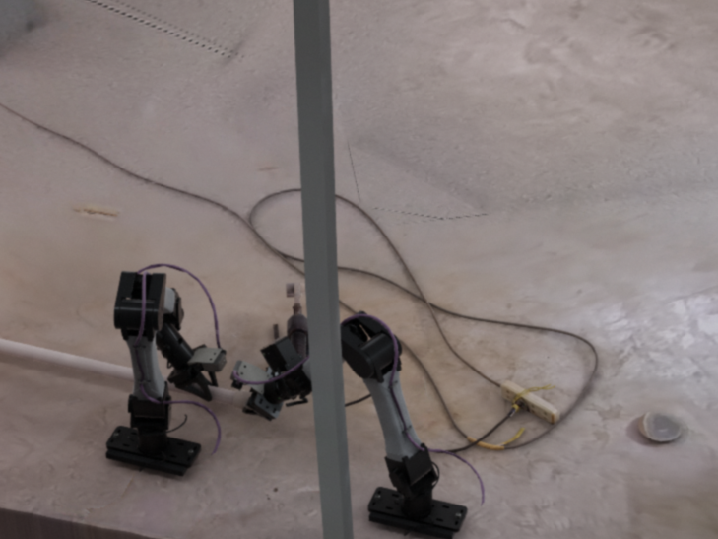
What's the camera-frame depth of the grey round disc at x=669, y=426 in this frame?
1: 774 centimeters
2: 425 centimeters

2

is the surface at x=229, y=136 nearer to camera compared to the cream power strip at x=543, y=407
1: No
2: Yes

1

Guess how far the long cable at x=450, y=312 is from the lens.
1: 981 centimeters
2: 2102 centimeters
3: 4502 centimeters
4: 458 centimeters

4

